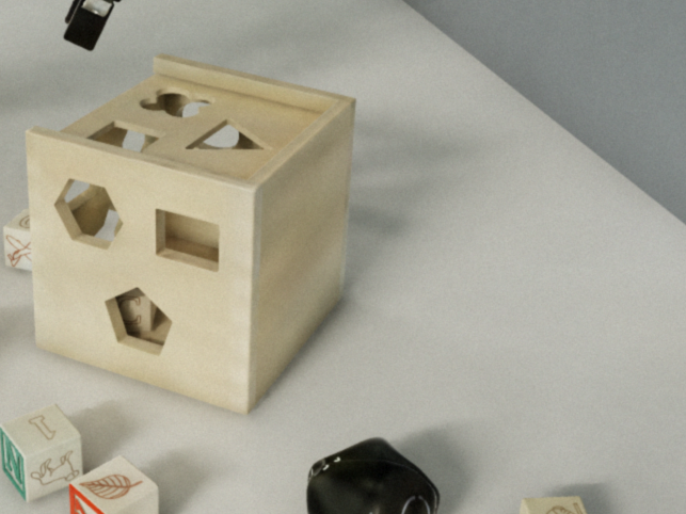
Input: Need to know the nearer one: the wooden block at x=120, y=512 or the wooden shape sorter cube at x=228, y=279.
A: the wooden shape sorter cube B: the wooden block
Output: B
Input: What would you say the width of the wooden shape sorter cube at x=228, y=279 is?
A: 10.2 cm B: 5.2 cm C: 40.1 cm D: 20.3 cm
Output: D
